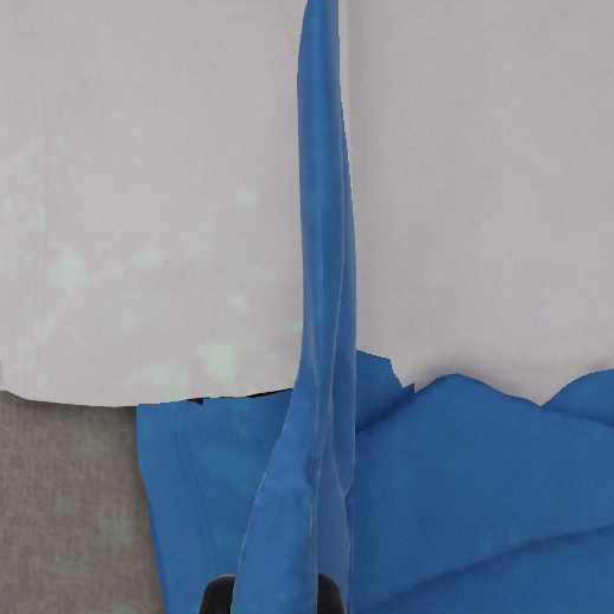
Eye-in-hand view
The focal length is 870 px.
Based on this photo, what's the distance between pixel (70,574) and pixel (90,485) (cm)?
3.0 cm
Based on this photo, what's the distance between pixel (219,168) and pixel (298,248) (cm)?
3.0 cm
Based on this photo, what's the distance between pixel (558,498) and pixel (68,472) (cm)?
13.8 cm
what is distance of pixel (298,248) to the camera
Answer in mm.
228 mm
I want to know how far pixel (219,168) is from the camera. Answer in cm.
22.7 cm
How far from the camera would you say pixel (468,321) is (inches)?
8.2 in
